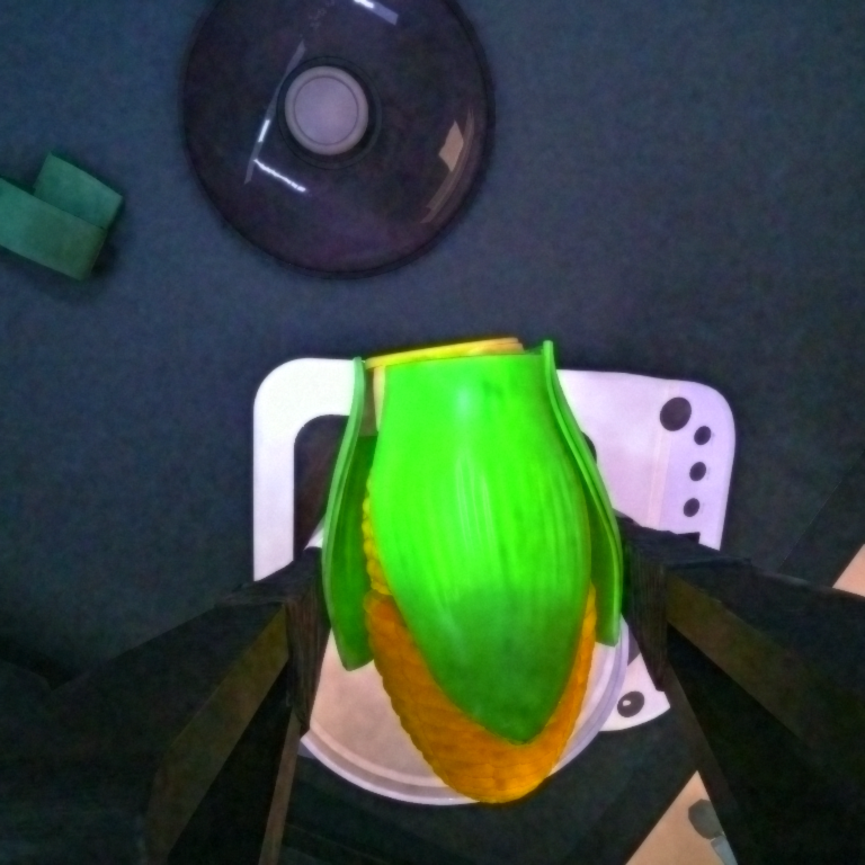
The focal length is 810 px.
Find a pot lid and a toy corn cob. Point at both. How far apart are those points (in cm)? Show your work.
Pot lid: at (356, 170), depth ≈ 29.0 cm
Toy corn cob: at (517, 568), depth ≈ 11.7 cm
Gap across the image ≈ 12.0 cm
Depth gap = 29.0 - 11.7 = 17.3 cm
Straight-line distance = √(gap across the image² + depth gap²) = √(12.0² + 17.3²) = 21.1 cm
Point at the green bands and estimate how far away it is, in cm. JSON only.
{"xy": [48, 224], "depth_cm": 27.9}
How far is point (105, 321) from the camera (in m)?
0.317
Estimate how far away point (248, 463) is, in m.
0.336
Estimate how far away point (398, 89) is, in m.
0.282
